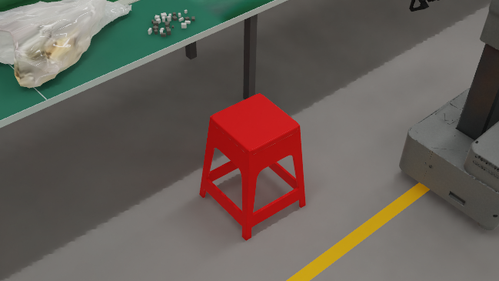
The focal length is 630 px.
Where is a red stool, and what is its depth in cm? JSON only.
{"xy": [248, 142], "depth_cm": 221.8}
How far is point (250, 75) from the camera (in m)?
2.920
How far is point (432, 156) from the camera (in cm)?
251.4
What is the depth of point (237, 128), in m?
2.263
